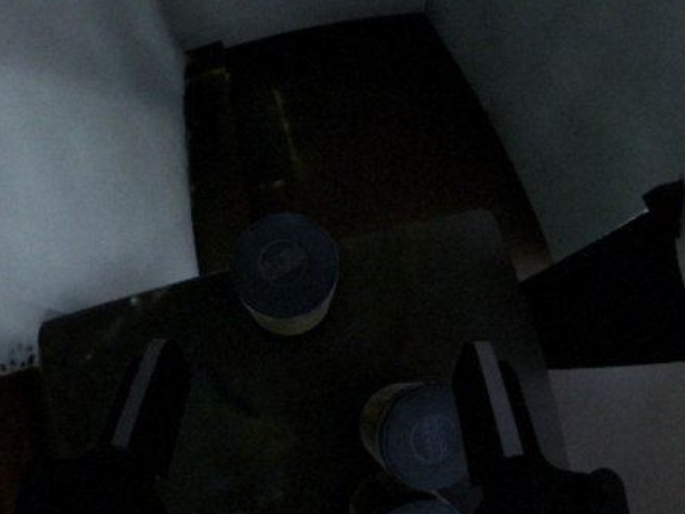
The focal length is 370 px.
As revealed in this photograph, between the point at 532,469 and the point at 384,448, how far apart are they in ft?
0.696

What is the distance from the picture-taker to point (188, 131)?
134.1 cm

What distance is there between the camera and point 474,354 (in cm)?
9.4

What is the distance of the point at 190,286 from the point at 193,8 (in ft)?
5.007

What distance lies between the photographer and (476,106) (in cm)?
142.8

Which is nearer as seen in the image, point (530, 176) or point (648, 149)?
point (648, 149)

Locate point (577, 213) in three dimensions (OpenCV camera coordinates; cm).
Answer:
(75.0, -15.1, 102.3)

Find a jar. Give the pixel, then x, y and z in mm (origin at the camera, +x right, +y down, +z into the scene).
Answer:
(372, 427), at (25, 144, 289)

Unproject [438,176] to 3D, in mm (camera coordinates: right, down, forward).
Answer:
(355, -302, 1323)

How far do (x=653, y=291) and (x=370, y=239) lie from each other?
30.8 centimetres

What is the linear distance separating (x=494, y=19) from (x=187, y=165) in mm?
1271

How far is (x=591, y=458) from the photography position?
3.259 ft

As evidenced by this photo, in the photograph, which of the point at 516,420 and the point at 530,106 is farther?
the point at 530,106

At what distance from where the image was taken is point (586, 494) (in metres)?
0.058

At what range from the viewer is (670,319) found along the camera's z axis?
0.778 ft

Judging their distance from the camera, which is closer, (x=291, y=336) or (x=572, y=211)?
(x=291, y=336)

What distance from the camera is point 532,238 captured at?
1246 millimetres

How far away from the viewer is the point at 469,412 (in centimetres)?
9.2
